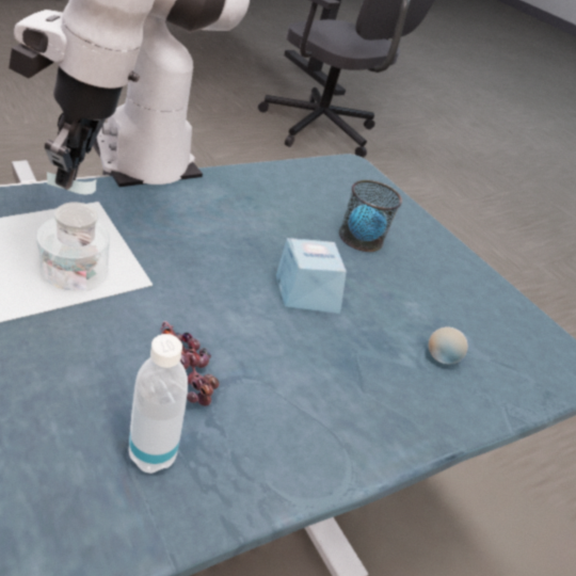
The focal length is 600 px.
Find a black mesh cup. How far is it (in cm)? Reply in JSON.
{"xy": [352, 241], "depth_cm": 108.3}
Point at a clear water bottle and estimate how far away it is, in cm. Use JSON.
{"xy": [149, 402], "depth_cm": 59.9}
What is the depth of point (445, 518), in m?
1.528
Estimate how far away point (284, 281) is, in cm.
93.0
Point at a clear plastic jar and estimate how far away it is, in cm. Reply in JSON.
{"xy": [62, 280], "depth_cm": 84.9}
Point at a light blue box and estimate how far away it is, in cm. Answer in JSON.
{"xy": [323, 285], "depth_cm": 89.5}
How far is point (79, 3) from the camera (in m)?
0.611
